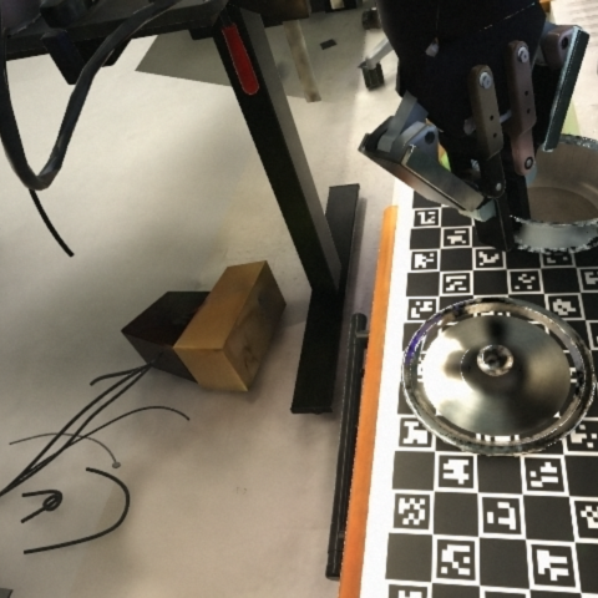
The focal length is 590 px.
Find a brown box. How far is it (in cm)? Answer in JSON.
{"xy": [237, 312], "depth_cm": 106.2}
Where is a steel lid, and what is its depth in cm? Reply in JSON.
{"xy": [480, 391], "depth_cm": 30.3}
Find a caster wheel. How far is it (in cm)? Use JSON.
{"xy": [374, 75], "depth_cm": 170.7}
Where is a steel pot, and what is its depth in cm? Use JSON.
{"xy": [586, 196], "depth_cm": 37.5}
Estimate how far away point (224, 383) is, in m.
1.101
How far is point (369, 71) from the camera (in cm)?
170.2
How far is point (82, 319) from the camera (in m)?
1.340
